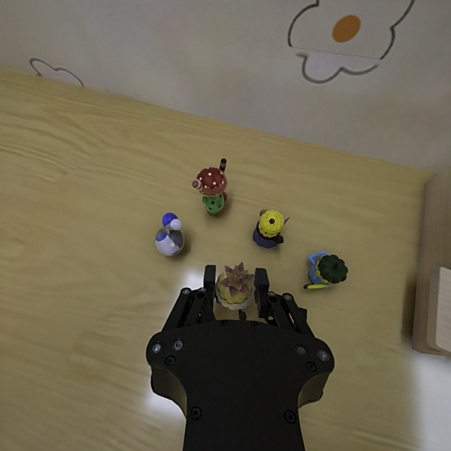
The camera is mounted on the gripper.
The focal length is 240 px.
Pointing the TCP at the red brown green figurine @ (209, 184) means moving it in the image up.
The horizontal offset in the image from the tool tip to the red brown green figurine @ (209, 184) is 2.2 cm left.
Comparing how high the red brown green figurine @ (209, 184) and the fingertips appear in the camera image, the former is higher.
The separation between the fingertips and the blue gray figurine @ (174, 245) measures 6.9 cm.
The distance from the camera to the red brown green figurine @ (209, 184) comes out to 20.8 cm.
